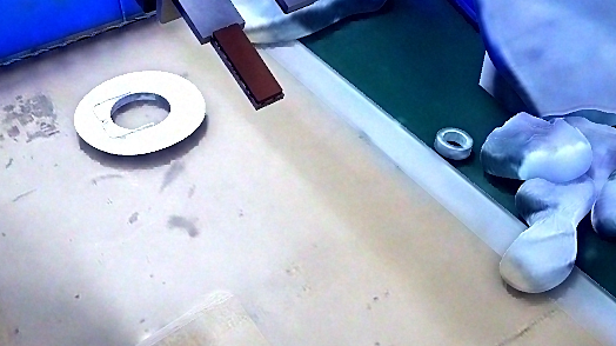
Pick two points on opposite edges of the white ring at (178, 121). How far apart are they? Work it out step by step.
Actual size ≈ 12.7 cm
Edge pixels: (76, 128), (203, 96)
Size in pixels = √((203 − 76)² + (128 − 96)²) = 131 px
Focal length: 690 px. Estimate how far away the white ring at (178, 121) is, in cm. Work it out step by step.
Distance = focal length × actual size ÷ size in pixels = 690 × 12.7 ÷ 131 = 66.9 cm
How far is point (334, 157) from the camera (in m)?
0.662
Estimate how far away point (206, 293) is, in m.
0.546
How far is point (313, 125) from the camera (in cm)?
69.6
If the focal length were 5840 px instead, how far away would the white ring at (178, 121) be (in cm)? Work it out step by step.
Distance = focal length × actual size ÷ size in pixels = 5840 × 12.7 ÷ 131 = 566.2 cm
